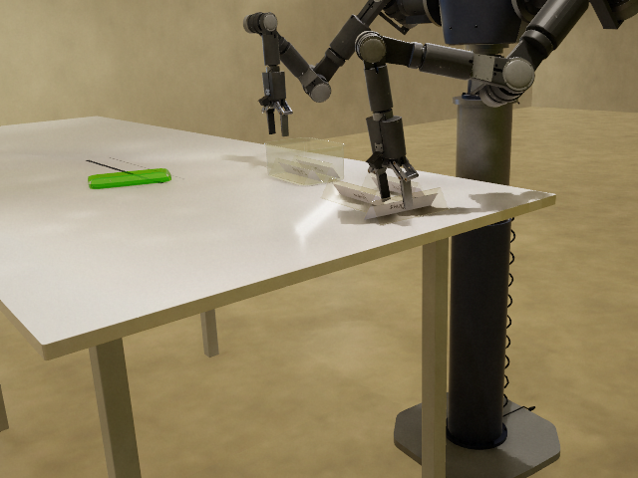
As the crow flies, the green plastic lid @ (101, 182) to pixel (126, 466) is 3ft.
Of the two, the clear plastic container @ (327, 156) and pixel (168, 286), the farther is the clear plastic container @ (327, 156).
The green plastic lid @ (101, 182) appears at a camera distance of 7ft.
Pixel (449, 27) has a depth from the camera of 6ft.
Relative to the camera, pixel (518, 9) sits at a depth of 6ft.
